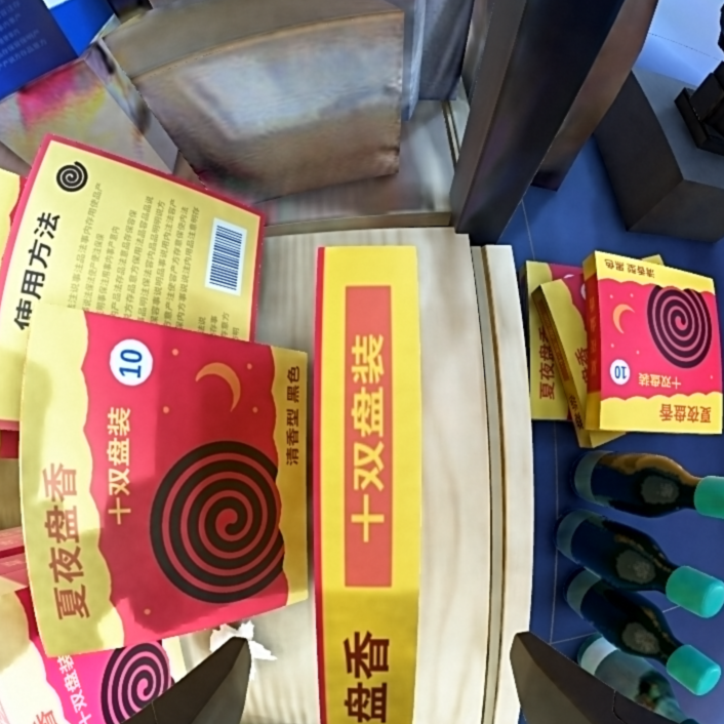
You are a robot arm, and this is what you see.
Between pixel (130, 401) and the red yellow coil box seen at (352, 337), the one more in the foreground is the red yellow coil box seen at (352, 337).
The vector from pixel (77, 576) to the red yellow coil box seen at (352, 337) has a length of 13.2 cm.
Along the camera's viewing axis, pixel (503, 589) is 19.9 cm out.
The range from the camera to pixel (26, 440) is 10.4 cm.
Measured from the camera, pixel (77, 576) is 10.8 cm away.
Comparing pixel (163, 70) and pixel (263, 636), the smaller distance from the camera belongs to pixel (163, 70).
